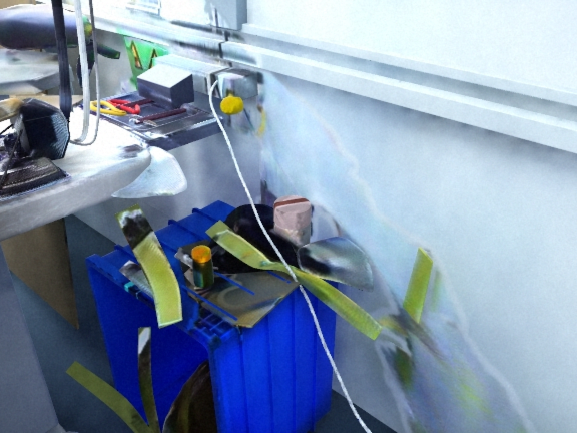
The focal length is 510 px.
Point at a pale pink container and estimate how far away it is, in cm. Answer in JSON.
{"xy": [295, 208], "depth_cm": 110.8}
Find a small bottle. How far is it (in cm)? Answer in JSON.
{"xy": [202, 254], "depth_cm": 98.4}
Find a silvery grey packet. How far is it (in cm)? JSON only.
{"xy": [348, 266], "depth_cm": 111.8}
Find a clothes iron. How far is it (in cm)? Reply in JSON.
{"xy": [39, 146], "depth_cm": 82.8}
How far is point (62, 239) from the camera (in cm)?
140.5
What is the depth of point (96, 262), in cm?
109.1
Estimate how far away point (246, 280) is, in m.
1.043
